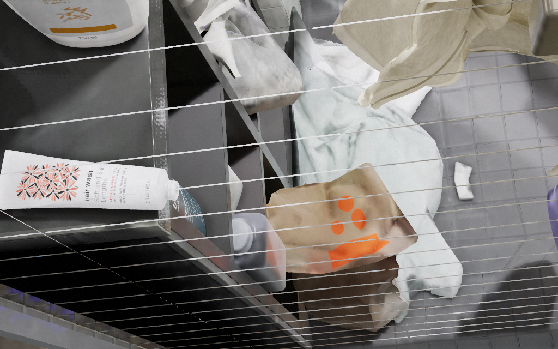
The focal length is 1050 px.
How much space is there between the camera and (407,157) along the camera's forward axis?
1.576m

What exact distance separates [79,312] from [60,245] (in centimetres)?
38.6

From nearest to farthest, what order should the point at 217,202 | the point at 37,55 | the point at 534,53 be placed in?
the point at 534,53 → the point at 37,55 → the point at 217,202

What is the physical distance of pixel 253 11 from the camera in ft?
4.481

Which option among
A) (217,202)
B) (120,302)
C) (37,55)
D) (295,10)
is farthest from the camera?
(295,10)

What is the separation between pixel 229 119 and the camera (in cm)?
120.8

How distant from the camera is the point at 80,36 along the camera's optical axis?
0.781 meters

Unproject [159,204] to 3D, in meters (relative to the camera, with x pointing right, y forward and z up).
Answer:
(-0.084, 0.742, -0.021)

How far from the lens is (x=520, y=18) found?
88.7cm

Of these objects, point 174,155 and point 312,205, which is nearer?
point 174,155

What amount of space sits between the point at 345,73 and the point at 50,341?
0.754m

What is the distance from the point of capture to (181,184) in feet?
3.502

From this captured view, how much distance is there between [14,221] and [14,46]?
139 millimetres

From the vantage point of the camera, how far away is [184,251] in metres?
0.851

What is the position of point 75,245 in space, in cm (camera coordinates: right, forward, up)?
(-16.3, 84.1, -5.7)

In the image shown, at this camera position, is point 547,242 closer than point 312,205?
No

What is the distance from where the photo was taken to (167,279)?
1.014 metres

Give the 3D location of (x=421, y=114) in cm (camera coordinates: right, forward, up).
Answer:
(23.3, 171.7, 9.9)

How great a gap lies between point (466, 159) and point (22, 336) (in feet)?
2.831

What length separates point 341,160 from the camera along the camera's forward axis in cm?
157.3

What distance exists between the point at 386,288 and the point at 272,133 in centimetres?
29.1

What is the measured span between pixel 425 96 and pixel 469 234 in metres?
0.241
